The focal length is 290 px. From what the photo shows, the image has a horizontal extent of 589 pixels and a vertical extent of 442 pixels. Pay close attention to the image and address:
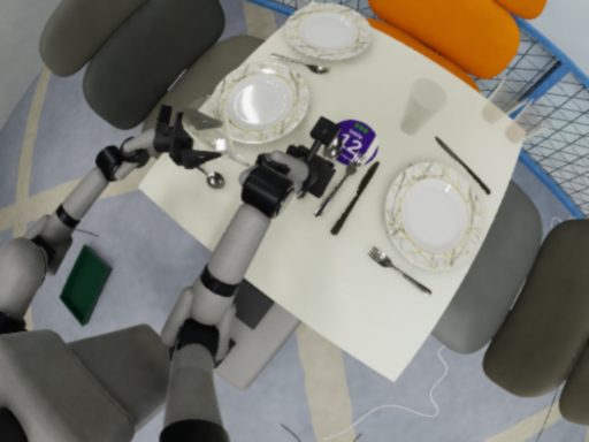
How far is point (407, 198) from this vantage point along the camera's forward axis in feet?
2.061

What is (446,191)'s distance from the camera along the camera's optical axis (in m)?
0.629

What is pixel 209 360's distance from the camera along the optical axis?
1.304ft

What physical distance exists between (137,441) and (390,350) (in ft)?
5.557

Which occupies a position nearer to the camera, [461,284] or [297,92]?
[297,92]

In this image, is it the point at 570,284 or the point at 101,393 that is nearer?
the point at 101,393

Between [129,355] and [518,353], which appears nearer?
[129,355]

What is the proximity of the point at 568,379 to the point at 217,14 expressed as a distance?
171.8cm

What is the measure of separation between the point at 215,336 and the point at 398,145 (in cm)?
57.9

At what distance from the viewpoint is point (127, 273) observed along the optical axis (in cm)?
139.9

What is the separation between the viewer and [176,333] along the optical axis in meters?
0.417

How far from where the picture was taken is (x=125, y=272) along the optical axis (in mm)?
1401

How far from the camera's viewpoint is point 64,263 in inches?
56.45

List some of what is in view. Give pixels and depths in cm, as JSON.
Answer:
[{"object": "white marbled plate", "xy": [321, 32], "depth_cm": 72.2}, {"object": "clear drinking glass", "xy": [426, 100], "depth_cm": 58.9}, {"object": "green crate", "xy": [91, 281], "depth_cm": 139.2}]

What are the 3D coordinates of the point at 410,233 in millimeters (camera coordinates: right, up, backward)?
(259, -27, -615)

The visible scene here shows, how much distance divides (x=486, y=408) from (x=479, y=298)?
0.989 meters

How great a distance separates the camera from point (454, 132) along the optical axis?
0.660 meters

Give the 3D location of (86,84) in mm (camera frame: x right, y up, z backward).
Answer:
(-696, 457, -724)
